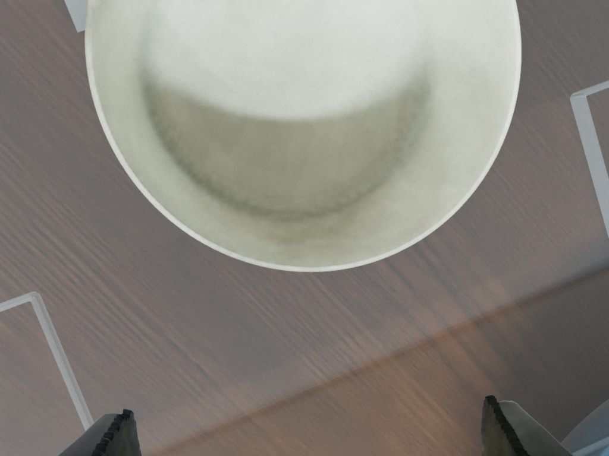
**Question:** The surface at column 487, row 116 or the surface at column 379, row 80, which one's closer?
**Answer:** surface at column 487, row 116

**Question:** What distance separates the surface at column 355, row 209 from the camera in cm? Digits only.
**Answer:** 22.4

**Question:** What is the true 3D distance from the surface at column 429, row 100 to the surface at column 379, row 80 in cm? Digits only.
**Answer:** 1.8

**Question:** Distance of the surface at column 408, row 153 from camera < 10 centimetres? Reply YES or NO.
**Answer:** NO

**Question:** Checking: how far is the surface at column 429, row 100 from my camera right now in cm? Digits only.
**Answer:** 22.9

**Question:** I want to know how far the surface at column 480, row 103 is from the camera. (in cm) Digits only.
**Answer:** 20.5

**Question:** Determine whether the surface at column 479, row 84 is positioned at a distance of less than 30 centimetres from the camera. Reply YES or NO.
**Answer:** YES

